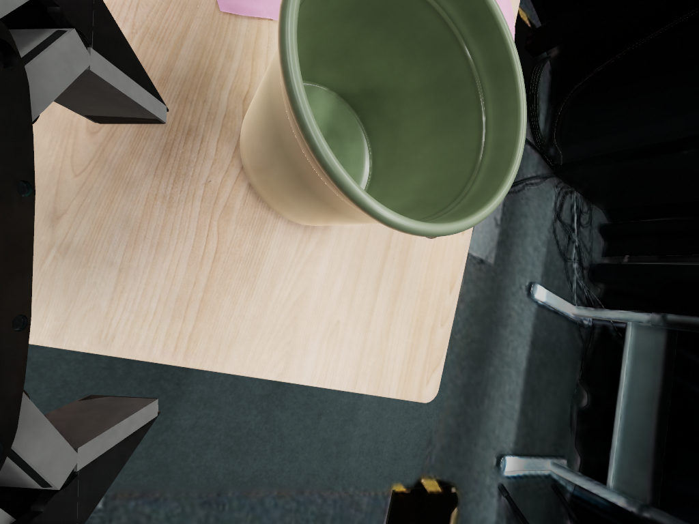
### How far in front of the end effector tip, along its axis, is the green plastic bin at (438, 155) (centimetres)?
22.6 centimetres

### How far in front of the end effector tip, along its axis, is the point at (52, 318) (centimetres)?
13.8 centimetres

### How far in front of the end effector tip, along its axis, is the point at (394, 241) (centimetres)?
34.0 centimetres

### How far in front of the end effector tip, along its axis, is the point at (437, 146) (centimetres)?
22.9 centimetres

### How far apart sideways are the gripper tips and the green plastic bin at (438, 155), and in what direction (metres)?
0.157 metres right

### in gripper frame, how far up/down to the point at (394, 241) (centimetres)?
3.1 centimetres up

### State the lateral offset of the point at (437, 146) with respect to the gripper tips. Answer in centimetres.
15.7 centimetres right

